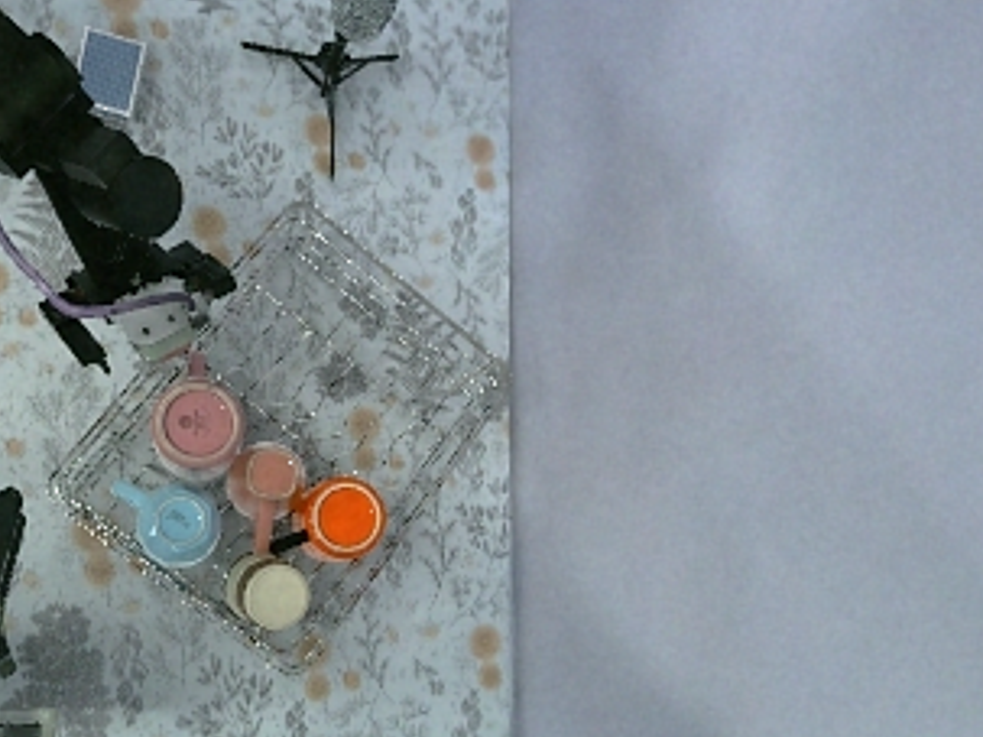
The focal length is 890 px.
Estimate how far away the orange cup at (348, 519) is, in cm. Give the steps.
Real size ≈ 9.8 cm
Endpoints: (292, 519), (385, 519)
Size in the image = 385 − 292 = 93 px
Distance from the camera = focal length × real size / size in the image = 890 × 9.8 / 93 = 93.8 cm
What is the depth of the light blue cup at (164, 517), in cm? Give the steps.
Real size ≈ 7.6 cm
Endpoints: (163, 564), (166, 484)
Size in the image = √((166 − 163)² + (564 − 484)²) = 80 px
Distance from the camera = focal length × real size / size in the image = 890 × 7.6 / 80 = 84.5 cm
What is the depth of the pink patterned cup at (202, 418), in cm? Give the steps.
Real size ≈ 9.2 cm
Endpoints: (169, 469), (223, 387)
Size in the image = √((223 − 169)² + (469 − 387)²) = 98 px
Distance from the camera = focal length × real size / size in the image = 890 × 9.2 / 98 = 83.6 cm
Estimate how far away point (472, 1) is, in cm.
115.2
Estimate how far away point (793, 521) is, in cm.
59.7
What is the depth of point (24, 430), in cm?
93.3
